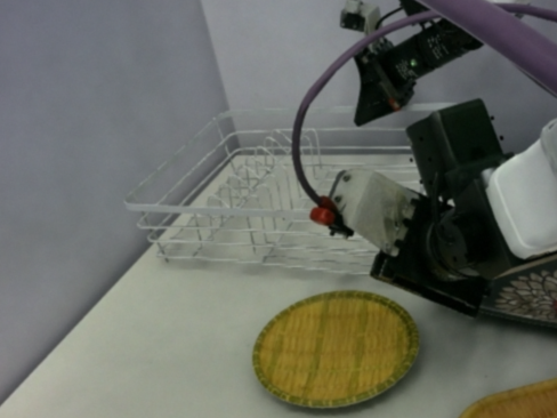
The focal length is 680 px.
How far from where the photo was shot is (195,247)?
3.336 feet

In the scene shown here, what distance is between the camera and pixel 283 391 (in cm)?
68.7

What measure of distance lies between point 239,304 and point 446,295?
1.133 feet

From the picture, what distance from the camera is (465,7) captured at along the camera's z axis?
127mm

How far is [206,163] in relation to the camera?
121.2 cm

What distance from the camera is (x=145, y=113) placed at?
1048mm

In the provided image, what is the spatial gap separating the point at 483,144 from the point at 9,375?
0.632 metres

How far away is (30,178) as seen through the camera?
0.845m

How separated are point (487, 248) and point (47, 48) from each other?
65.5 centimetres

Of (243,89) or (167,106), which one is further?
(243,89)

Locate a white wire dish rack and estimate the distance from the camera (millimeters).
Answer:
(228, 211), 844 millimeters

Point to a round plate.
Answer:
[366, 332]

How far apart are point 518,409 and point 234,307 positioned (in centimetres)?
37.6

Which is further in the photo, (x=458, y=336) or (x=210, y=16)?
(x=210, y=16)

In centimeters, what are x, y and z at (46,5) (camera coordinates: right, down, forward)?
(-29.3, -25.7, 85.8)

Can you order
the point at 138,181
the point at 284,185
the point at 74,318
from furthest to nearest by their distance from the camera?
the point at 284,185 → the point at 138,181 → the point at 74,318

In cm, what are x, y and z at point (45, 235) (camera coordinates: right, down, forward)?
(-29.9, 3.4, 87.0)

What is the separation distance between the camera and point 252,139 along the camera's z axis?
1.310m

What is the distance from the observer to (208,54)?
121.4 cm
